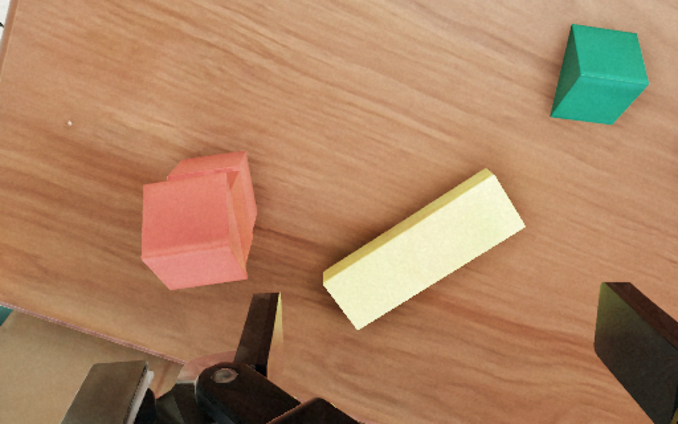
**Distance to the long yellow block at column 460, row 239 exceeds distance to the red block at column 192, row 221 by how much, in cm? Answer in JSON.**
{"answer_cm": 6.8}

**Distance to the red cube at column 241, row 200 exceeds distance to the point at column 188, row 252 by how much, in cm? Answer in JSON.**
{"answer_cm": 3.7}

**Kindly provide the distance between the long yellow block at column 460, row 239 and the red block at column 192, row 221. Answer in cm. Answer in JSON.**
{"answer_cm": 12.3}

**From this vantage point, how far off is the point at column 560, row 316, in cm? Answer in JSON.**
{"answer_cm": 29.3}

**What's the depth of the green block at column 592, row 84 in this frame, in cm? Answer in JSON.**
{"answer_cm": 24.1}

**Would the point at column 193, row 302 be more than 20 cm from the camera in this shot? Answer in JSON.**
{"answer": true}

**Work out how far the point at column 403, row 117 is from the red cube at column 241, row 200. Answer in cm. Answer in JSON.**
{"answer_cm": 8.3}

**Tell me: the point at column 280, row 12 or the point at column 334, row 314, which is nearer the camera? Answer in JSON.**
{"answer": "point at column 280, row 12"}

